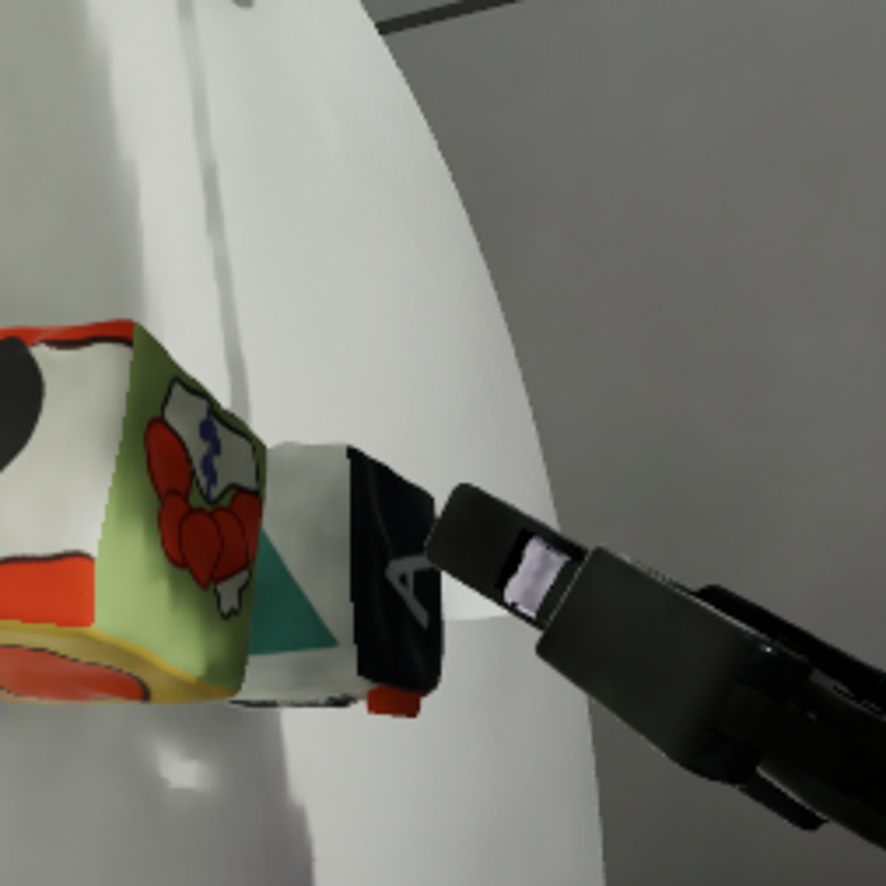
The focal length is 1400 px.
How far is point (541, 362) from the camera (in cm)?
127.4
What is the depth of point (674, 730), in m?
0.248
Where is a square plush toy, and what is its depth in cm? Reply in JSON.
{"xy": [96, 474], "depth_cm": 31.9}
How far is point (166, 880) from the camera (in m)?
0.469
